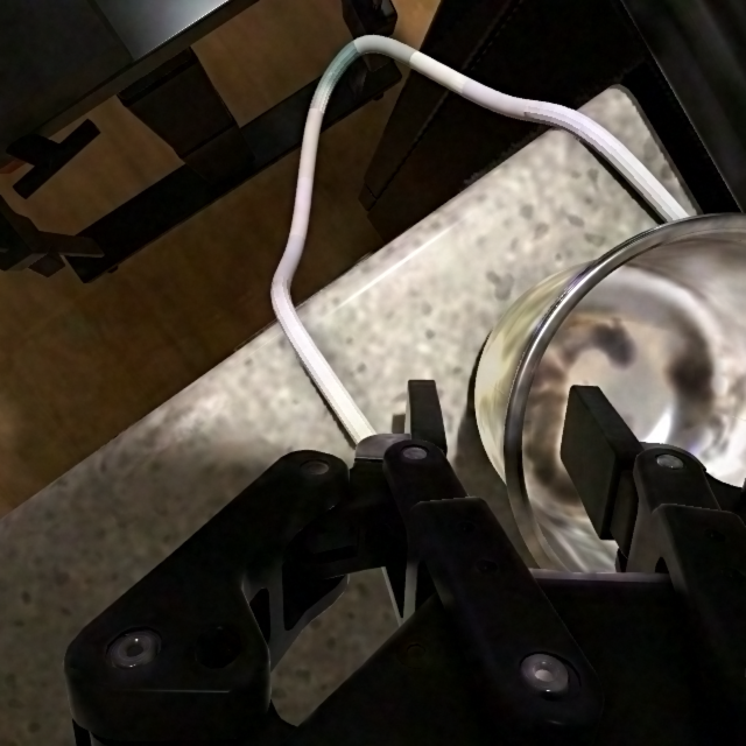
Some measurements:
> Are my fingertips within 0.04 m of the point at (555, 222)? Write 1 for yes and 0 for no.
0
> how far do the fingers have to go forward to get to the point at (526, 18)
(in m)
Approximately 0.150 m
> Fingertips: closer than 0.1 m to the point at (459, 133)? Write 1 for yes and 0 for no.
0
> Is the point at (526, 18) leftward or rightward of the gripper?
Right
